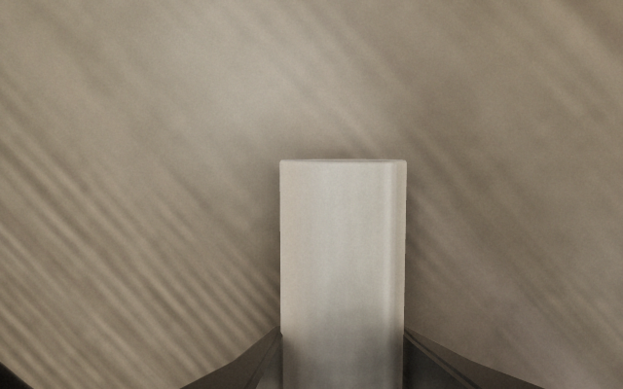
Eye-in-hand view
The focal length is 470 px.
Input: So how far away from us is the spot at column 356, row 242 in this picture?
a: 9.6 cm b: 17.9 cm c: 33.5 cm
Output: a
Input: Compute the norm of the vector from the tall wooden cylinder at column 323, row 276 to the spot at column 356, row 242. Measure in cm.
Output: 1.0 cm
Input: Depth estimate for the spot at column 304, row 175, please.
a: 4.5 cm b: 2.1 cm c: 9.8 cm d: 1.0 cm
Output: c
